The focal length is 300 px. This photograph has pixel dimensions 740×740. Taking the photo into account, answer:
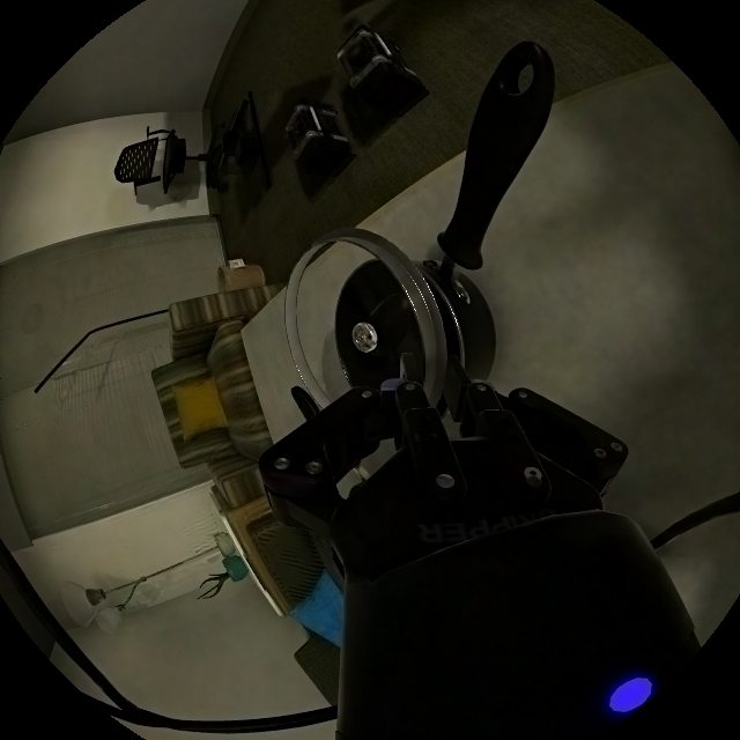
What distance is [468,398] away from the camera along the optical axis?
12.1 centimetres

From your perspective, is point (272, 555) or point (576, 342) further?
point (272, 555)

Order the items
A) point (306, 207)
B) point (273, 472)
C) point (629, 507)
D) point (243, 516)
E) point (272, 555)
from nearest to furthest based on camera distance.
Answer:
point (273, 472)
point (629, 507)
point (272, 555)
point (243, 516)
point (306, 207)

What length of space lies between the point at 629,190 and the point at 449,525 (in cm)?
22.7

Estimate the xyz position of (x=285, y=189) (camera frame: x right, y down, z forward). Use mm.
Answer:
(-431, -917, 1278)

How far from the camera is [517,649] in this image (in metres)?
0.021

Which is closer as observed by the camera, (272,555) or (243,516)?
(272,555)

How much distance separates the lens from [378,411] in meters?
0.117

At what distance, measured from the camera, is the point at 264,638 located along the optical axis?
1.083 meters

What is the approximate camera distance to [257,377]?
0.779 meters

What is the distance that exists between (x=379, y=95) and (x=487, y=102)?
78.8cm

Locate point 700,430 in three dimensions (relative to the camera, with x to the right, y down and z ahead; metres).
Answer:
(0.233, 0.043, 0.113)

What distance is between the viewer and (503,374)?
0.242 meters

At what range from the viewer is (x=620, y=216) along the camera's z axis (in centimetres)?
13.1

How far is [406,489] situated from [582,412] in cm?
19.5

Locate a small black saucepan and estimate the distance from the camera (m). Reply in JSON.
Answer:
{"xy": [522, 123], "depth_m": 0.085}

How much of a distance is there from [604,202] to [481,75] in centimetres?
72.4

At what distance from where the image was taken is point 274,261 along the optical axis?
1539 millimetres
